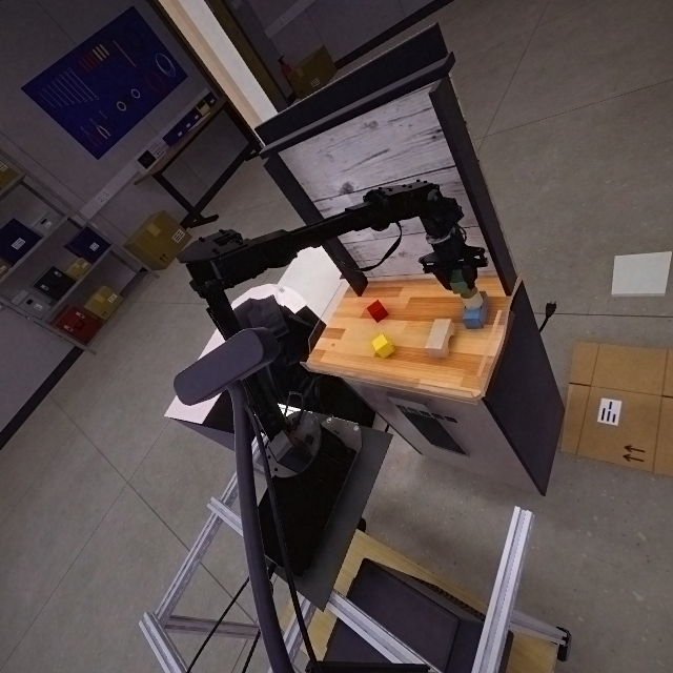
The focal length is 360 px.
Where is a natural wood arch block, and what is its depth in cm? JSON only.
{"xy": [437, 348], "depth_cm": 60.1}
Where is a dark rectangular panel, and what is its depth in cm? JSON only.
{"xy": [448, 443], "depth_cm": 82.8}
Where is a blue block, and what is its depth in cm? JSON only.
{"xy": [469, 317], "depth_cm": 60.4}
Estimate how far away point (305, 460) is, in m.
0.488
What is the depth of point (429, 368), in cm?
62.3
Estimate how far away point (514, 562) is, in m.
0.419
